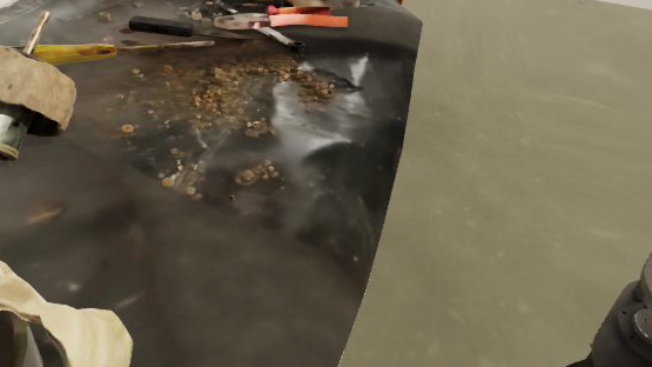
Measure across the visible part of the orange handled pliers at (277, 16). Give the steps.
True size ≈ 16.3 cm
Opposite edges: (216, 18), (329, 15)
Size in pixels = √((329 − 216)² + (18 − 15)²) = 113 px
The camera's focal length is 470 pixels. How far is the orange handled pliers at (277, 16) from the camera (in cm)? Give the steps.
Distance = focal length × true size ÷ size in pixels = 470 × 16.3 ÷ 113 = 67.8 cm
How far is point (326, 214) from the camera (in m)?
0.356
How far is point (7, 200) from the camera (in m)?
0.330
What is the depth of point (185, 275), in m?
0.297
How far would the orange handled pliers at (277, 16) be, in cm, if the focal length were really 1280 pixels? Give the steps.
Distance = focal length × true size ÷ size in pixels = 1280 × 16.3 ÷ 113 = 184.6 cm
